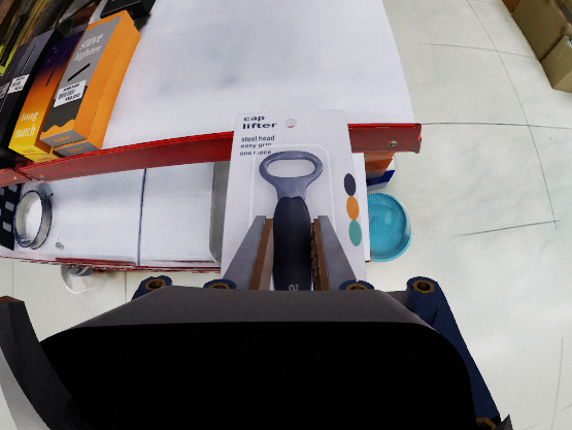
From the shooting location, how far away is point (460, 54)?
51.15 inches

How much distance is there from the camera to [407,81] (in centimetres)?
129.0

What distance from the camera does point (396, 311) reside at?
0.69 inches

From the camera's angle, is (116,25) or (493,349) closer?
(116,25)

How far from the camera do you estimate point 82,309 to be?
1232 millimetres

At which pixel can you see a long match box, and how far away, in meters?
(49, 83), 0.258 meters

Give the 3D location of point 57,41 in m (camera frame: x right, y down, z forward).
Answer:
(-0.349, -0.254, 0.288)

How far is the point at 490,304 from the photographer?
3.394ft

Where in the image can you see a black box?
[11, 113]

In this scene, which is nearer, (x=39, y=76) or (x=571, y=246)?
(x=39, y=76)

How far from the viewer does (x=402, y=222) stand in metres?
1.09

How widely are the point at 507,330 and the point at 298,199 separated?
1.42 metres

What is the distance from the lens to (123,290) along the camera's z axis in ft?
4.03

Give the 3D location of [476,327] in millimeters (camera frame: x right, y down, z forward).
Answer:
(826, 502, 1023)

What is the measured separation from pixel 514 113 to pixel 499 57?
1.410 ft

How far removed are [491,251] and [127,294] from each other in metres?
1.70

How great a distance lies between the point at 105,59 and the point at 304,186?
0.984 feet

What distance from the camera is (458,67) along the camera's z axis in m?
1.28

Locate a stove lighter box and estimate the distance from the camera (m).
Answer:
(102, 51), 0.256 m

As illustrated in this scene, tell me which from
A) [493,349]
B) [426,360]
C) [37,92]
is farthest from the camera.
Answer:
[493,349]
